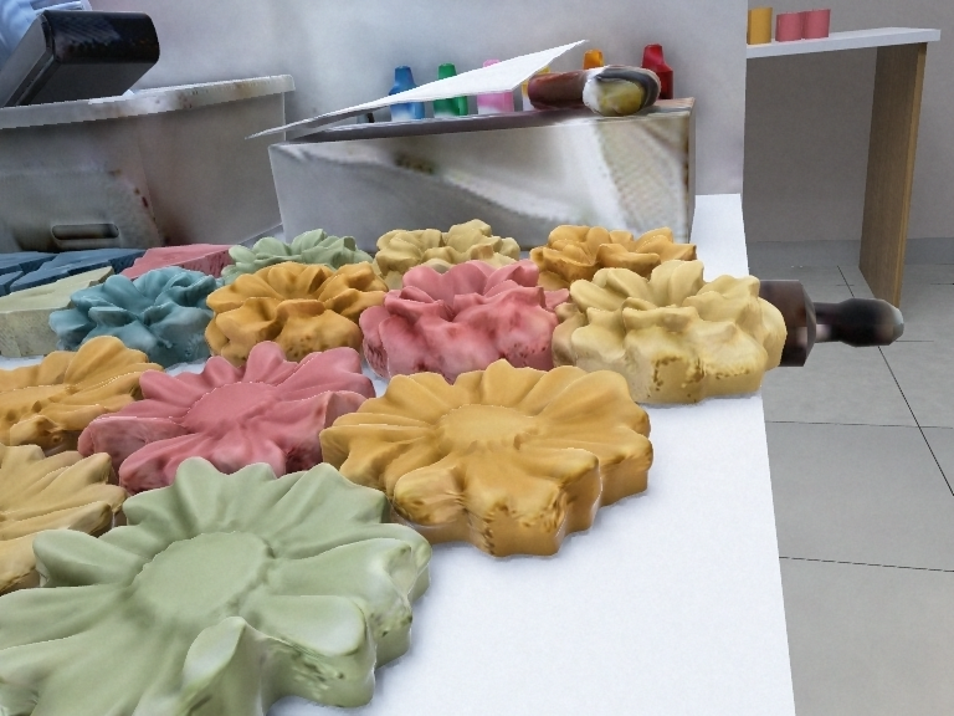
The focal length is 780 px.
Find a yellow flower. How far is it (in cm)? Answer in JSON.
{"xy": [658, 359], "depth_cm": 15.8}
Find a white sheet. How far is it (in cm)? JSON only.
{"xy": [486, 82], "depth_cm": 25.4}
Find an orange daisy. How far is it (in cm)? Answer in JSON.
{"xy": [532, 479], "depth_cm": 12.3}
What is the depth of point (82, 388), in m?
0.19
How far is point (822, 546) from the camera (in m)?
1.32
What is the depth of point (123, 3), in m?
0.40
